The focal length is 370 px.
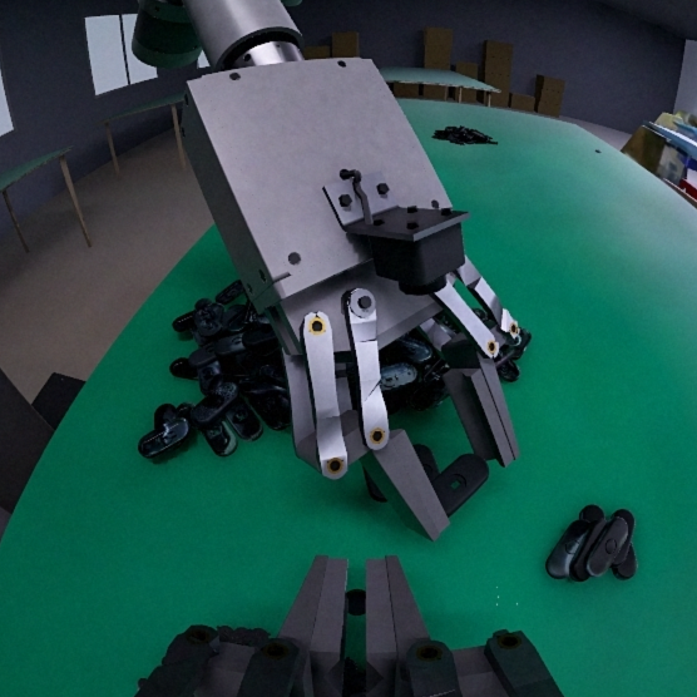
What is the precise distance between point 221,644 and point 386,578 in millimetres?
61

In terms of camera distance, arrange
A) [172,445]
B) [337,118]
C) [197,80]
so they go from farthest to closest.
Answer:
1. [172,445]
2. [337,118]
3. [197,80]

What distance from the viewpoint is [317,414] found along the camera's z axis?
0.122m

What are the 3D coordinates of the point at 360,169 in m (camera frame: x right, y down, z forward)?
(0.004, -0.069, 0.130)

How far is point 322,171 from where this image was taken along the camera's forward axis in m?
0.123

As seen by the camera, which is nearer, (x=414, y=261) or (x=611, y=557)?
(x=414, y=261)

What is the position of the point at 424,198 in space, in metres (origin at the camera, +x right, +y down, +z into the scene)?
(0.032, -0.063, 0.143)

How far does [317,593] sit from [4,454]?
451mm

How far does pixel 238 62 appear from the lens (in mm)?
119

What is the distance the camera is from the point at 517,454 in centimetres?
17.2

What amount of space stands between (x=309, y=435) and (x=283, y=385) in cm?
11.6

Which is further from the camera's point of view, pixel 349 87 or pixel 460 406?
pixel 460 406

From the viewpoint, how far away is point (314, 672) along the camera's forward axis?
0.069 metres

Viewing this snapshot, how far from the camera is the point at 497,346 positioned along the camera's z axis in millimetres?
161

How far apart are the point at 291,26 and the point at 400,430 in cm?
18.5

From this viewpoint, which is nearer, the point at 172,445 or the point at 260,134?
the point at 260,134

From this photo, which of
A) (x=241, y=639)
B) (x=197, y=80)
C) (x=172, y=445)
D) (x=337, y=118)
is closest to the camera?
(x=197, y=80)

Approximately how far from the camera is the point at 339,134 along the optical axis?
0.416 ft

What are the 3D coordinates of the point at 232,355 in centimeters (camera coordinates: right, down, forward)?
(-9.7, 0.6, 29.7)

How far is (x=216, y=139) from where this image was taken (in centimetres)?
10.6

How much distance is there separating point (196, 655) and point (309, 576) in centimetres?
5.6

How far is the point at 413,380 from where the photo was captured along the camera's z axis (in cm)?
27.4

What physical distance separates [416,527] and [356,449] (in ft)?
0.183
